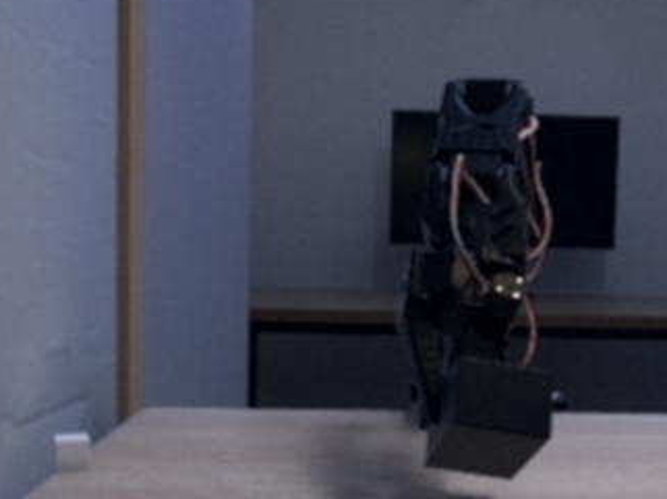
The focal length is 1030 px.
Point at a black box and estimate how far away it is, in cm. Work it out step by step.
Pixel: (491, 444)
Edges: (441, 411), (552, 430)
Size in the image = √((552 - 441)² + (430 - 411)²) = 113 px
True size ≈ 5.9 cm
Distance = focal length × true size / size in the image = 1030 × 5.9 / 113 = 53.8 cm
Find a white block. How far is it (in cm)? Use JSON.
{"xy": [67, 454], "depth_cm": 63.0}
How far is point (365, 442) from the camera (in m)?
0.738
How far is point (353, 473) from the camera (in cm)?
64.3
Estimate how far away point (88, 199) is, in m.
0.882
